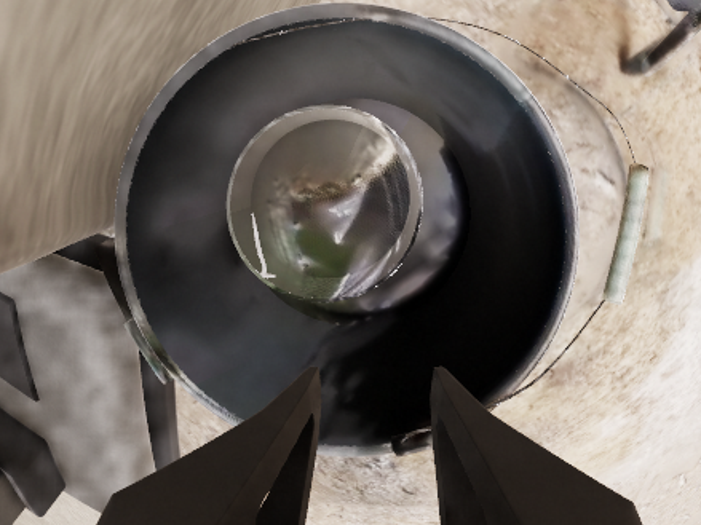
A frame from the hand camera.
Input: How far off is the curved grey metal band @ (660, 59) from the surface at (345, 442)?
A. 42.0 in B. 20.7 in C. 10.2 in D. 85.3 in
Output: B.
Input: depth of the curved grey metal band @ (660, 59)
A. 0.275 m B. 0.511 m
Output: A.
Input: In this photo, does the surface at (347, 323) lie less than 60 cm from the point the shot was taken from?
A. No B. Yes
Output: B.
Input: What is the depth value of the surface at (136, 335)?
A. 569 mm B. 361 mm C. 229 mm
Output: C.
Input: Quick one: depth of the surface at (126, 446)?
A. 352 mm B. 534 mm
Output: A.
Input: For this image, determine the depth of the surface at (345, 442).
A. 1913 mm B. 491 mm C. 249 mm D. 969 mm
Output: C.
